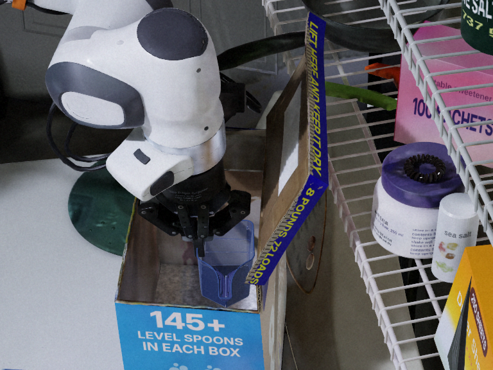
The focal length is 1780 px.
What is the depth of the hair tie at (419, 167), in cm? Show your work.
Real span ~ 4.4 cm
Edge pixels: (403, 165), (445, 171)
Apparent span = sqrt((445 - 403)**2 + (171 - 165)**2) = 42 px
Distance = focal length * real span / apparent span = 1780 * 4.4 / 42 = 186.5 cm
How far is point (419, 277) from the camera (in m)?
3.062
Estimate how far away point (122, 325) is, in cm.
194.3
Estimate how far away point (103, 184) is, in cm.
244.3
